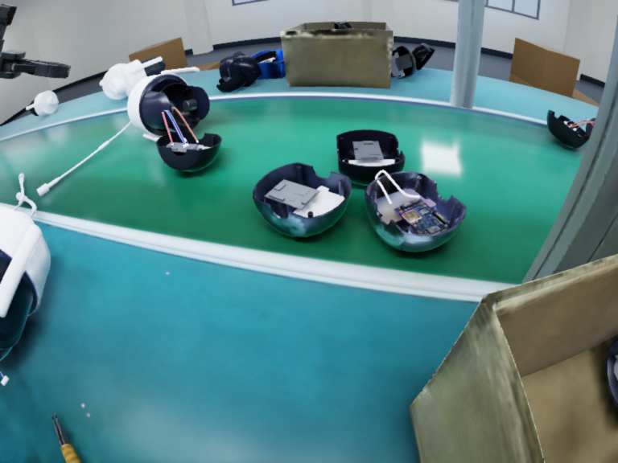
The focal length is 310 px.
- How far away from the viewer does the yellow wrapped tweezers at x=72, y=456 sit?
- 15.4 cm.
- How far away from the viewer does the point at x=155, y=200 sit?
- 43.8 cm.
- How far away from the viewer does the point at x=66, y=266 sit?
- 33.8 cm.
